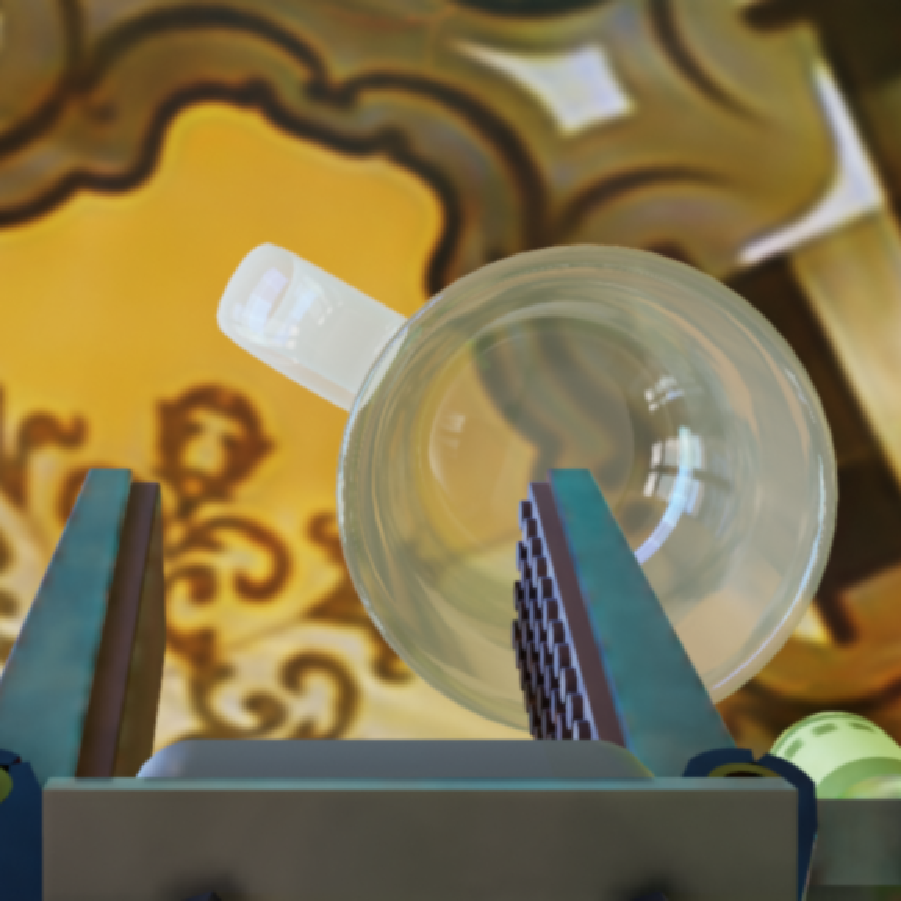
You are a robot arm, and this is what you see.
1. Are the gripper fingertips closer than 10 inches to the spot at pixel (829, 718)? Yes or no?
yes
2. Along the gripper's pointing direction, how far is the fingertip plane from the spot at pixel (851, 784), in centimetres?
9 centimetres
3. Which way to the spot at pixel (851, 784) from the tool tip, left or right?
right
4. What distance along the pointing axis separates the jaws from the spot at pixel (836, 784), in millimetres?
92 millimetres
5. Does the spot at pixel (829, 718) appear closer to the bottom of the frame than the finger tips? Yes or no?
yes
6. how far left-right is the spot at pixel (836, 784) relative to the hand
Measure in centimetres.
9 centimetres to the right
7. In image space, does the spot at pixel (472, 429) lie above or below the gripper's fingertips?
above
